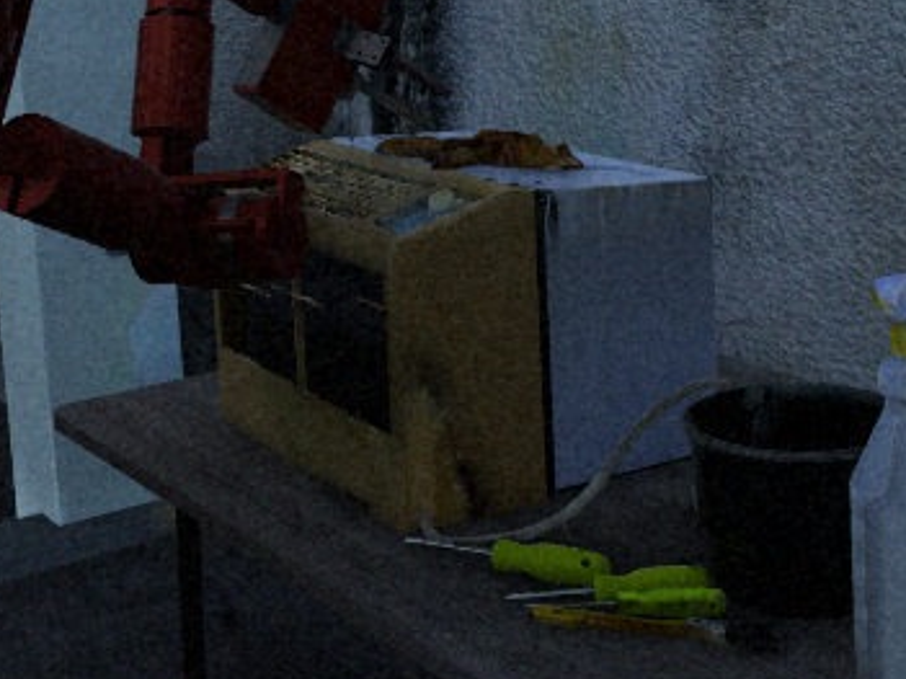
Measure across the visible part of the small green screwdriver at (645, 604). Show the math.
Actual size ≈ 14.0 cm
Endpoints: (527, 604), (724, 604)
Apparent size = 724 − 527 = 197 px
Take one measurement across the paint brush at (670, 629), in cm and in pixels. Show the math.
Actual size ≈ 17.0 cm
Endpoints: (534, 621), (776, 636)
Apparent size = √((776 − 534)² + (636 − 621)²) = 242 px
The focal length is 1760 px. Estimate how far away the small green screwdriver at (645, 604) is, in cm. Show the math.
Depth = focal length × actual size ÷ apparent size = 1760 × 14.0 ÷ 197 = 125.1 cm
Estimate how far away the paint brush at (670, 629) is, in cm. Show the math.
Depth = focal length × actual size ÷ apparent size = 1760 × 17.0 ÷ 242 = 123.6 cm
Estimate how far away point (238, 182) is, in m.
1.296
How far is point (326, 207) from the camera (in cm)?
161.6
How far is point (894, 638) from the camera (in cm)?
107.9
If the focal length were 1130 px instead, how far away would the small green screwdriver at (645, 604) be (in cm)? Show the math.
Depth = focal length × actual size ÷ apparent size = 1130 × 14.0 ÷ 197 = 80.3 cm
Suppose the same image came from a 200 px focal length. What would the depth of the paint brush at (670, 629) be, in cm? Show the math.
Depth = focal length × actual size ÷ apparent size = 200 × 17.0 ÷ 242 = 14.0 cm
